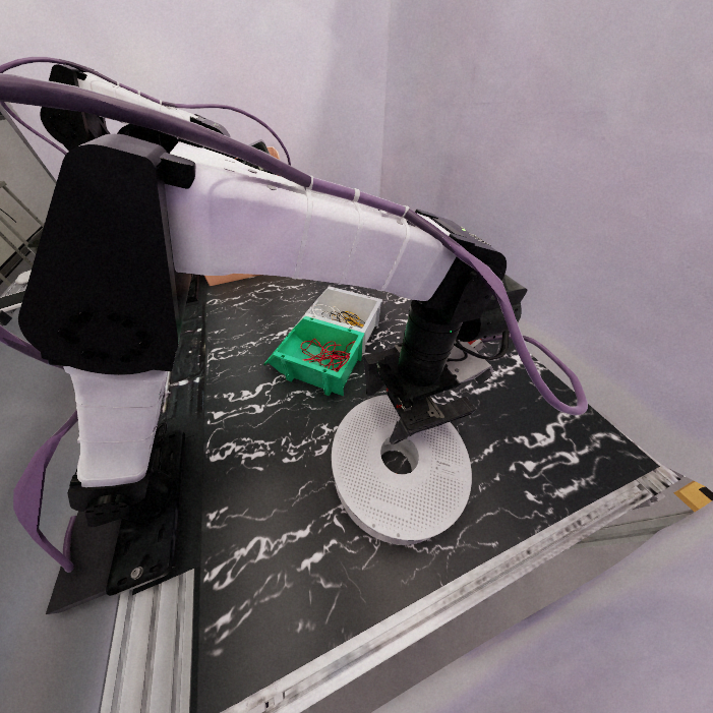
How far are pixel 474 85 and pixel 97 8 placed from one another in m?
0.897

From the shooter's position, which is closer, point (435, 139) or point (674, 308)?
point (674, 308)

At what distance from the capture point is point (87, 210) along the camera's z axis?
91 mm

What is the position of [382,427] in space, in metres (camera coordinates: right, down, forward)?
(0.039, 0.108, 0.406)

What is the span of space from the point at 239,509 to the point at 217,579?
78 millimetres

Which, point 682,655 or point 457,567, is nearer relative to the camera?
point 682,655

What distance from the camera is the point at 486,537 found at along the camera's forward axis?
0.378 meters

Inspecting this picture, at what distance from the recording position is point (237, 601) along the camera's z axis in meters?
0.329

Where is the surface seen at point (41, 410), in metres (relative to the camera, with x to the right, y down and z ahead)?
(-0.629, 0.103, 0.485)

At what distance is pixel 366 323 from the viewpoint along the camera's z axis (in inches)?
21.14

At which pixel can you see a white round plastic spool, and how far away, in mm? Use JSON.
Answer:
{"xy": [379, 496], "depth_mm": 345}

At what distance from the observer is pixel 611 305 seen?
0.447 m

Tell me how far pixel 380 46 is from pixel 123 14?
0.677 m

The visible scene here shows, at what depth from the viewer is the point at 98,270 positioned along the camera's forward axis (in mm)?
106

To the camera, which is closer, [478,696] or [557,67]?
[478,696]

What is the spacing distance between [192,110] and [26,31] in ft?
1.058

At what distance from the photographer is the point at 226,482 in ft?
1.352

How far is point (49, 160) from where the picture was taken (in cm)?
63.3
